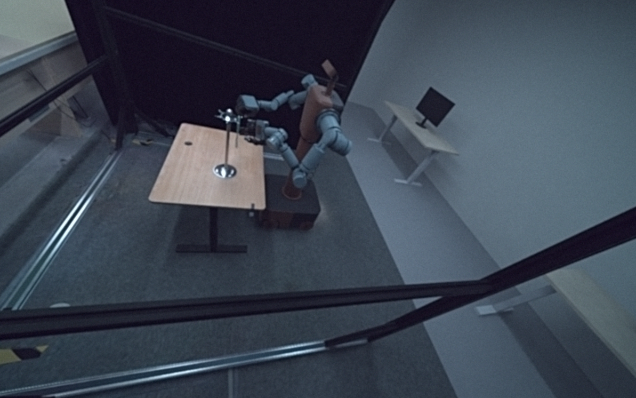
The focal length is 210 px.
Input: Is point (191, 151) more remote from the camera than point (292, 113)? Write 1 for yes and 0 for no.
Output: 0
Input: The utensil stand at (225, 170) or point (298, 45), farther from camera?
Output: Point (298, 45), by depth.
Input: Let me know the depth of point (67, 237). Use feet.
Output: 4.2 feet, roughly.
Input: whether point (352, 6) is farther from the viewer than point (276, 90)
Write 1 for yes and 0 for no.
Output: 0
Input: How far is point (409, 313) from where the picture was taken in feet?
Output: Around 4.0 feet.
